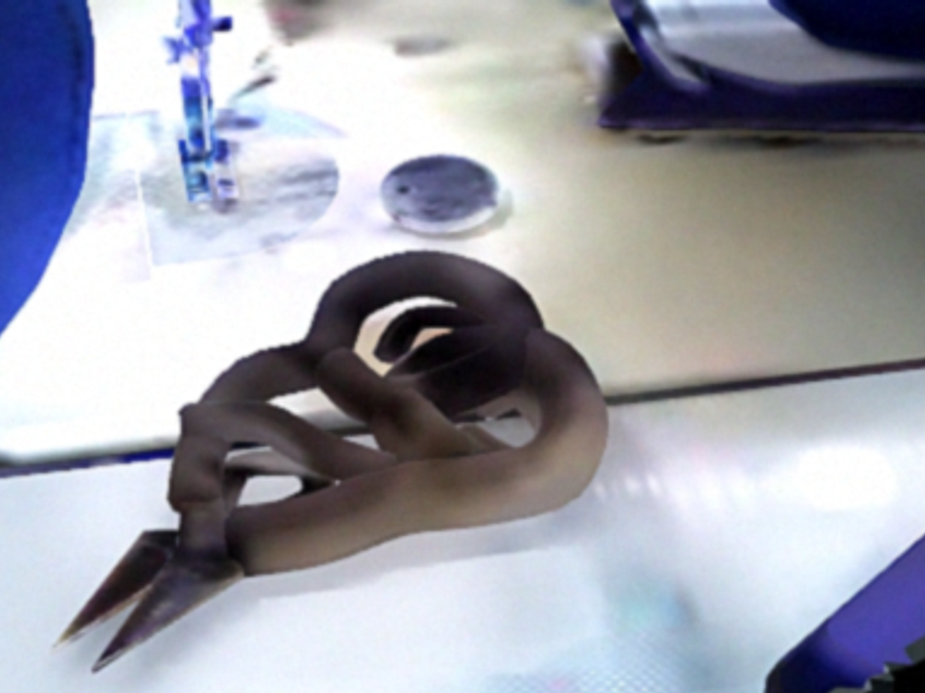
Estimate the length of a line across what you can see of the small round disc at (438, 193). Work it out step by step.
Physical size ≈ 2.6 cm
Edges: (379, 193), (501, 193)
Apparent size = 501 - 379 = 122 px
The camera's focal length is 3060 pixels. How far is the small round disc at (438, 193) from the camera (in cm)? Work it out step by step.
Depth = focal length × physical size / apparent size = 3060 × 2.6 / 122 = 65.2 cm
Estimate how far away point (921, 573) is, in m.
0.552
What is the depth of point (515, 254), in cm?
64.6
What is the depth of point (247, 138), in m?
0.681
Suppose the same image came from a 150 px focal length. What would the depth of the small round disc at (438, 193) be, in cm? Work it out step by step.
Depth = focal length × physical size / apparent size = 150 × 2.6 / 122 = 3.2 cm
